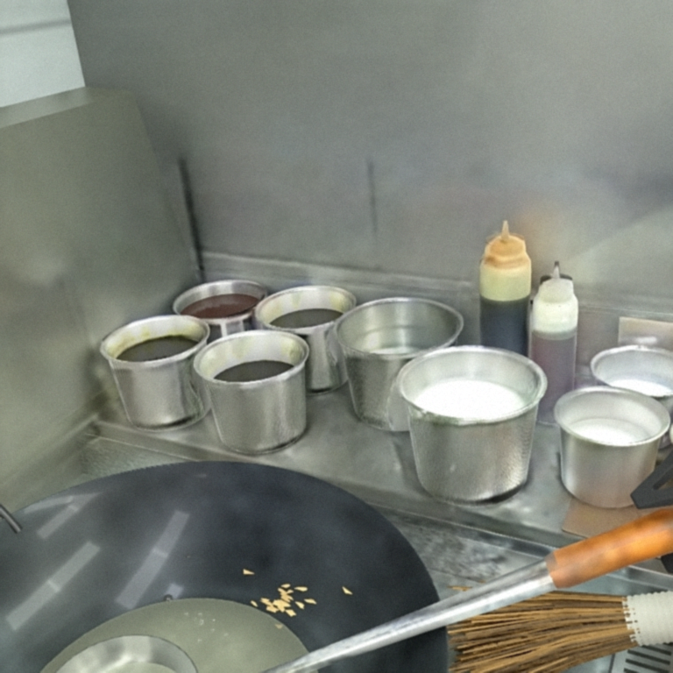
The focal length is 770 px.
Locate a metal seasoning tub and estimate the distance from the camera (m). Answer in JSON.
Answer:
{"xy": [619, 418], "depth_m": 0.926}

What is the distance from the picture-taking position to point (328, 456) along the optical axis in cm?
101.7

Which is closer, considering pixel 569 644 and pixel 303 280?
pixel 569 644

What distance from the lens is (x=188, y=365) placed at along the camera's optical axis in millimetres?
1075

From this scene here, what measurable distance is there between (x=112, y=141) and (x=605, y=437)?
2.863ft

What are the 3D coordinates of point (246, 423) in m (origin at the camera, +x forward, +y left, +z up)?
(1.008, 0.118, -0.115)

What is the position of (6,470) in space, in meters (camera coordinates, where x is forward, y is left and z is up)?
(1.026, 0.442, -0.179)

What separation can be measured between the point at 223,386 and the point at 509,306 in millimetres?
386

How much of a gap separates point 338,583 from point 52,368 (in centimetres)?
62.5

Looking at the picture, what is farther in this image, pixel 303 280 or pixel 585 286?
pixel 303 280

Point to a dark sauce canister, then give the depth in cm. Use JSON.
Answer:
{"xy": [145, 347], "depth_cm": 116.1}

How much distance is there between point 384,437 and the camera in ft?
3.43

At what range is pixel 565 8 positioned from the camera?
0.94 m

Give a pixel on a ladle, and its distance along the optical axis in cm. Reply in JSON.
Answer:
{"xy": [577, 556], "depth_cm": 52.4}

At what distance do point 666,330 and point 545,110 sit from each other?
0.33 meters

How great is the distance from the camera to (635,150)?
977 mm

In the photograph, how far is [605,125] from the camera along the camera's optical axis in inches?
38.59

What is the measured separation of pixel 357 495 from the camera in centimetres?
93.9

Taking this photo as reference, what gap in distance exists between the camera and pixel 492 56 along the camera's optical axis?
1.00 m

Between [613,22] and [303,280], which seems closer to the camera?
[613,22]
